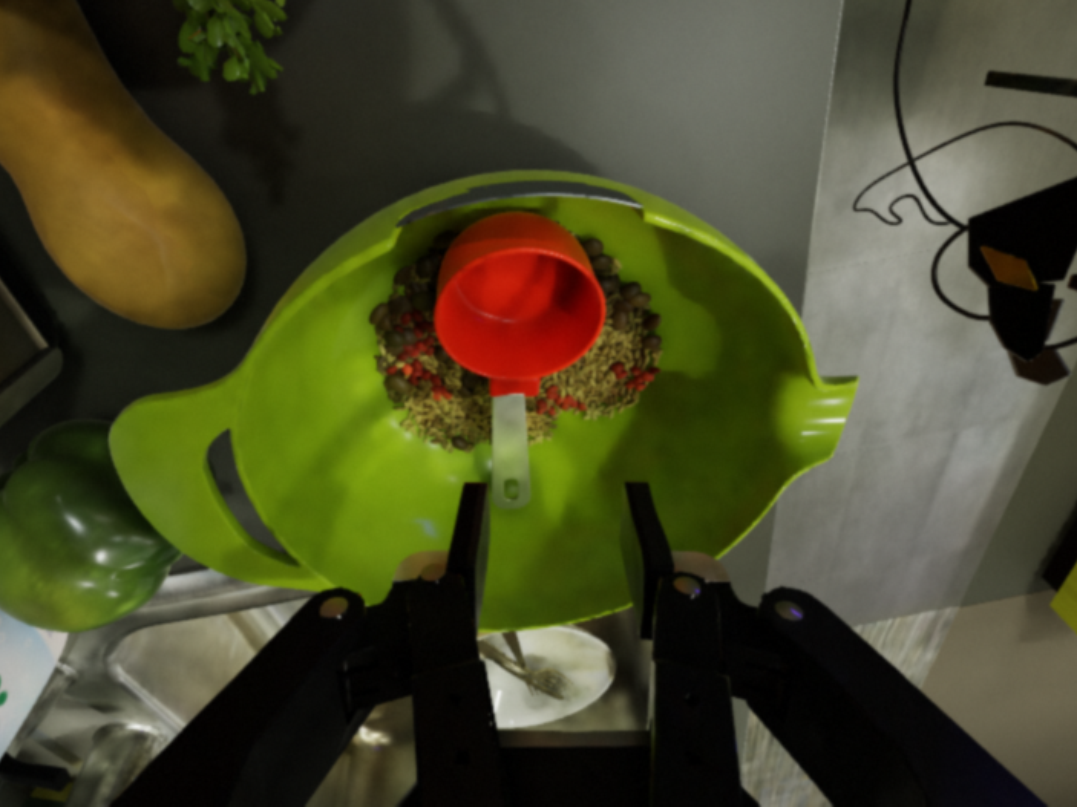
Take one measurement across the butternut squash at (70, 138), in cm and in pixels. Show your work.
Real span ≈ 4.2 cm
Endpoints: (12, 178), (133, 97)
Span in the image = sqrt((133 - 12)^2 + (178 - 97)^2) = 146 px
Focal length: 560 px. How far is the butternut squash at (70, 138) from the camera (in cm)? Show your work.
Distance = focal length * real span / span in the image = 560 * 4.2 / 146 = 16.1 cm
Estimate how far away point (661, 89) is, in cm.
21.0
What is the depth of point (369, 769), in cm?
68.0
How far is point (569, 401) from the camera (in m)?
0.270
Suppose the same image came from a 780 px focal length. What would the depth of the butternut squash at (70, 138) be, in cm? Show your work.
Distance = focal length * real span / span in the image = 780 * 4.2 / 146 = 22.4 cm
